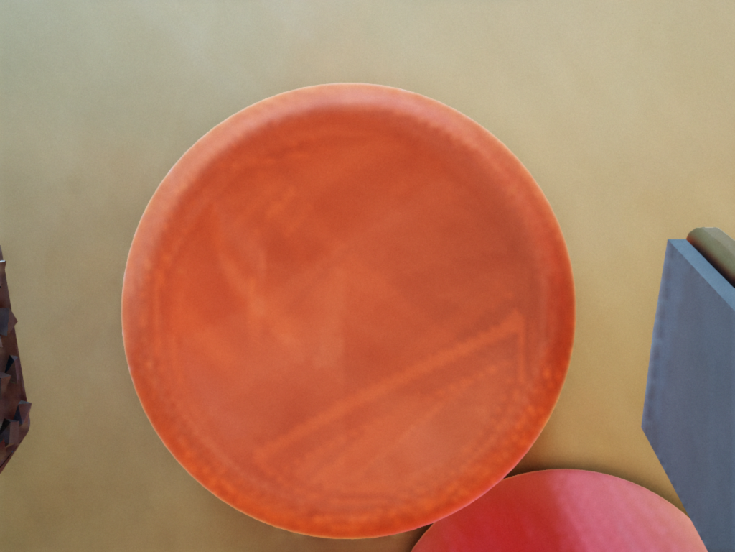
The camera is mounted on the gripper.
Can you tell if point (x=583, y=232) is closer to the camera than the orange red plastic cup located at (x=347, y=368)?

No.

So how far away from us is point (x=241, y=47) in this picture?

18.6 cm.

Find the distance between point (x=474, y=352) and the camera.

10.2 cm.

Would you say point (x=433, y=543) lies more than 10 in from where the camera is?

No.

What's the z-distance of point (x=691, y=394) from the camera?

8.8 cm.

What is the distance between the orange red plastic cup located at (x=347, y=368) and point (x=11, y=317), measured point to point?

3.8 cm.

